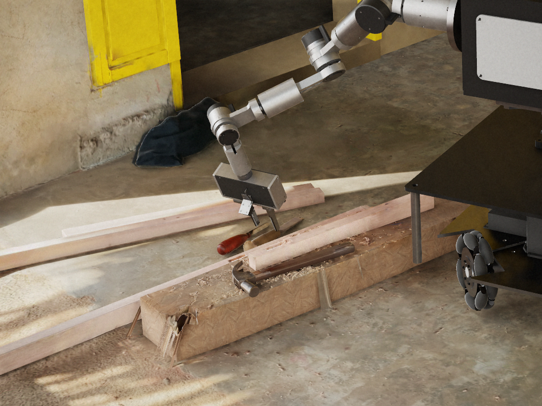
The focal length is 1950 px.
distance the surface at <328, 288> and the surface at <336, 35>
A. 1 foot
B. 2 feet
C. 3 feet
B. 2 feet

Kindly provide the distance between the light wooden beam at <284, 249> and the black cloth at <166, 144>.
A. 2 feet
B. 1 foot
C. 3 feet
C. 3 feet

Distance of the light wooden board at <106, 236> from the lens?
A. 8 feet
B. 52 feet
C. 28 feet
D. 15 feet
D. 15 feet

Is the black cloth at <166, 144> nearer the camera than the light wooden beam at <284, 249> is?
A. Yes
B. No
B. No

